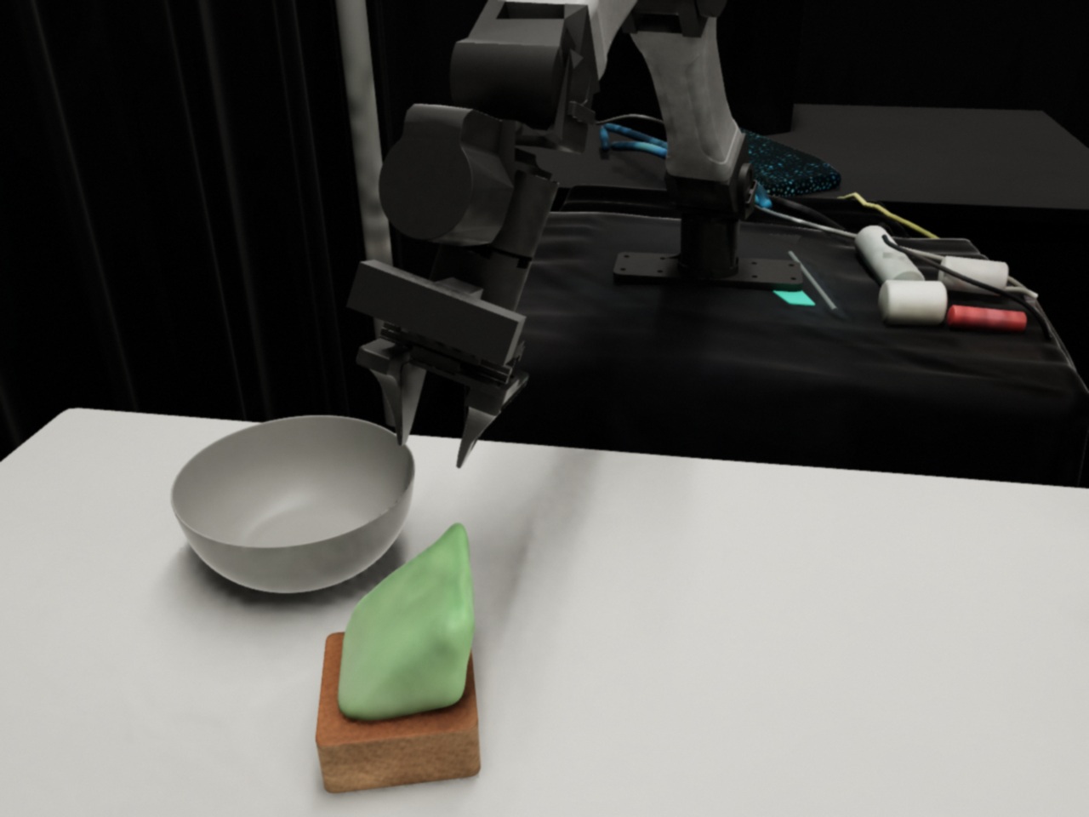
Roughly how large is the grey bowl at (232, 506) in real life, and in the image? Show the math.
True size ≈ 16.9 cm
Edge pixels: (181, 527), (414, 481)
Size in pixels = √((414 − 181)² + (527 − 481)²) = 237 px
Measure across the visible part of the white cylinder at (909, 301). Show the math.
True size ≈ 6.5 cm
Edge pixels: (878, 301), (946, 303)
Size in pixels = √((946 − 878)² + (303 − 301)²) = 68 px
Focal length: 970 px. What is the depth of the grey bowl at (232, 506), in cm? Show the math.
Depth = focal length × true size / size in pixels = 970 × 16.9 / 237 = 69.2 cm
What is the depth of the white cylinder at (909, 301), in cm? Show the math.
Depth = focal length × true size / size in pixels = 970 × 6.5 / 68 = 92.7 cm
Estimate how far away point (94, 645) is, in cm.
64.3
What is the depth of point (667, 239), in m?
1.166
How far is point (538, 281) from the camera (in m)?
1.062
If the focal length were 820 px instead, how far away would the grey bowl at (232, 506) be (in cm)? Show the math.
Depth = focal length × true size / size in pixels = 820 × 16.9 / 237 = 58.5 cm
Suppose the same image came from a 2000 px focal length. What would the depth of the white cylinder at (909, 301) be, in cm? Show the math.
Depth = focal length × true size / size in pixels = 2000 × 6.5 / 68 = 191.2 cm
